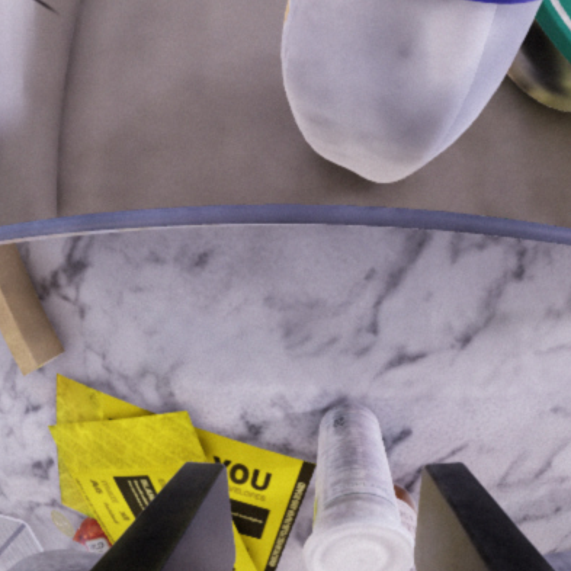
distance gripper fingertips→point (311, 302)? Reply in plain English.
The gap is 116 millimeters.
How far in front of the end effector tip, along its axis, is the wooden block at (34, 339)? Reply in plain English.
97 millimeters forward.
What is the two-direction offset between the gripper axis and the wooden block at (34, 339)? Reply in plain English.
Needs 147 millimeters to the left and 20 millimeters up to point at the wooden block at (34, 339).
